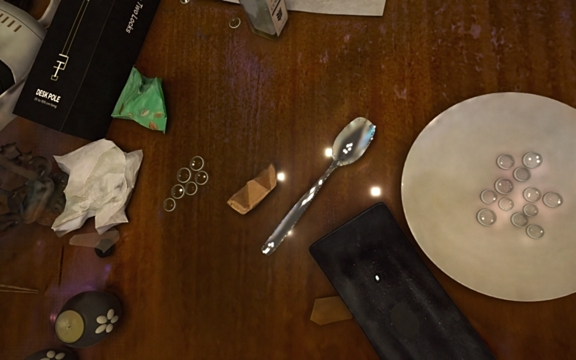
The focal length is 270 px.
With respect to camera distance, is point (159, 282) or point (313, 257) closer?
point (313, 257)

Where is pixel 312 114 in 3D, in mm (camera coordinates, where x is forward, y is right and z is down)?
(366, 33, -87)

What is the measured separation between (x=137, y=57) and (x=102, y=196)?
216 mm

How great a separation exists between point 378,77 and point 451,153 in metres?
0.131

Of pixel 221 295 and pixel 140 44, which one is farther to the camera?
pixel 140 44

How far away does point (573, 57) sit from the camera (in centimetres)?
32.1

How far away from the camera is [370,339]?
305mm

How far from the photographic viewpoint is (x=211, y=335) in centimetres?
35.3

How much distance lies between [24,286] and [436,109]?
63.0 cm

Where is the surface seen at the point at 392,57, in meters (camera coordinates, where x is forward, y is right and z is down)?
(0.357, 0.135, -0.159)

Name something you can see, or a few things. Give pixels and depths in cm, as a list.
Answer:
- black rectangular slab [423, 321]: 31.0 cm
- tea light holder [71, 332]: 32.7 cm
- white crumpled paper [90, 166]: 37.5 cm
- dark ornament [34, 203]: 37.0 cm
- small brown block [249, 195]: 34.8 cm

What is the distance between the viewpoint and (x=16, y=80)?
1.214 ft

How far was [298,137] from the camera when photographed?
36.5 cm

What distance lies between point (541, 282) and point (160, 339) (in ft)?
1.474

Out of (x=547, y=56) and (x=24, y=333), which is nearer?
(x=547, y=56)

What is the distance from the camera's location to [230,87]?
0.391m

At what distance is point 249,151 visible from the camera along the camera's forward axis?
0.374 metres

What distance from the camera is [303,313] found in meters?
0.337
